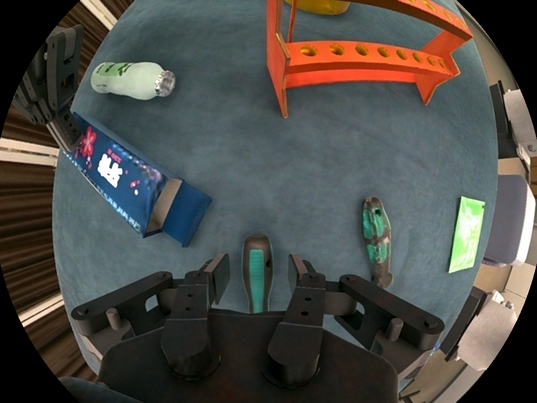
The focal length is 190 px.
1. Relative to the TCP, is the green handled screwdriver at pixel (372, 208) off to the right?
Yes.
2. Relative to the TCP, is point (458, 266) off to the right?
Yes.
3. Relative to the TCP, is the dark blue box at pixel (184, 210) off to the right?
No.
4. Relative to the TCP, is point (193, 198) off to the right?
No.
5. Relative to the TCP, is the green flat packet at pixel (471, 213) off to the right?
Yes.
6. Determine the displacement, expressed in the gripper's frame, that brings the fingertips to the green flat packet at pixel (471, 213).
Right 11.0 inches; up 1.2 inches; forward 0.8 inches.
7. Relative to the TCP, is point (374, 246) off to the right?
Yes.
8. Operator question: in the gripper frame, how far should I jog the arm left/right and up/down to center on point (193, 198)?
Left 2.1 inches; up 2.0 inches.
